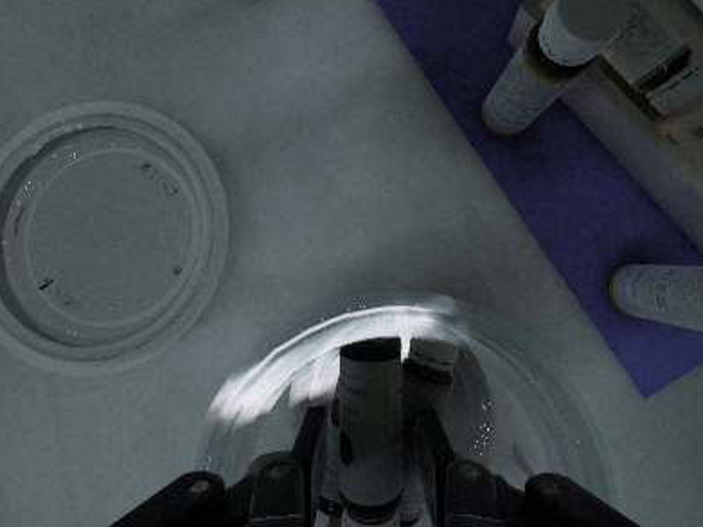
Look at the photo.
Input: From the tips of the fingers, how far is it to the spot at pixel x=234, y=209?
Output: 122 mm
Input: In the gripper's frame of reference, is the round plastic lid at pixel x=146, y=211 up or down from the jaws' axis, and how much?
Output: up 89 mm
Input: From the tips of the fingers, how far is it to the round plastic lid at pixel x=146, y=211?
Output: 152 mm
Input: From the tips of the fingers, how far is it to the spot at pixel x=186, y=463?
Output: 104 mm
